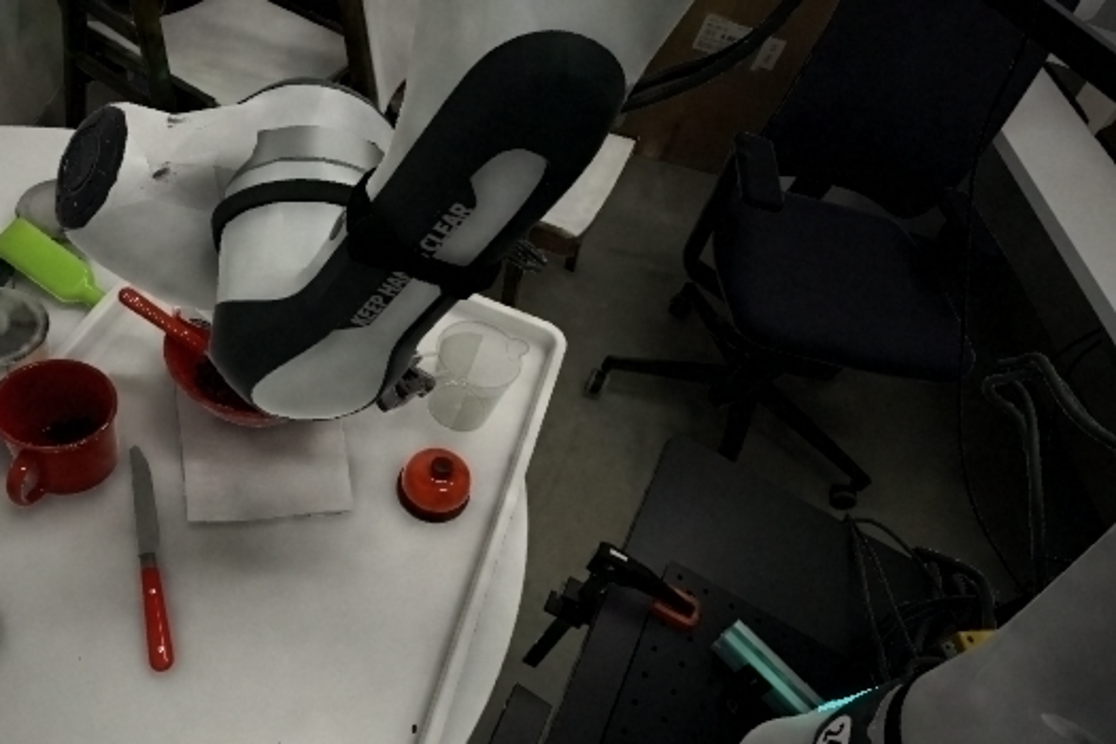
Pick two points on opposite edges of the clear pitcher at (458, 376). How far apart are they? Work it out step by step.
True size ≈ 10.4 cm
Edge pixels: (433, 416), (491, 325)
Size in pixels = √((491 − 433)² + (416 − 325)²) = 108 px
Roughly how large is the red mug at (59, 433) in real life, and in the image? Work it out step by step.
True size ≈ 11.2 cm
Edge pixels: (42, 361), (73, 493)
Size in pixels = √((73 − 42)² + (493 − 361)²) = 136 px
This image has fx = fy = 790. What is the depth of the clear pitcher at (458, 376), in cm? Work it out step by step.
Distance from the camera = focal length × true size / size in pixels = 790 × 10.4 / 108 = 76.1 cm
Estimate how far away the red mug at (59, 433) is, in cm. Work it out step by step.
Distance from the camera = focal length × true size / size in pixels = 790 × 11.2 / 136 = 65.1 cm
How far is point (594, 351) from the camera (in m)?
2.00
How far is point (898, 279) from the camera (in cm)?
166.3
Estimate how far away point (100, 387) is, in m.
0.66
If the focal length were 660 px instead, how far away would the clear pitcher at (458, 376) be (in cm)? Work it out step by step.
Distance from the camera = focal length × true size / size in pixels = 660 × 10.4 / 108 = 63.6 cm
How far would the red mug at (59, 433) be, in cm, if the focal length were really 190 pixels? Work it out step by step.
Distance from the camera = focal length × true size / size in pixels = 190 × 11.2 / 136 = 15.6 cm
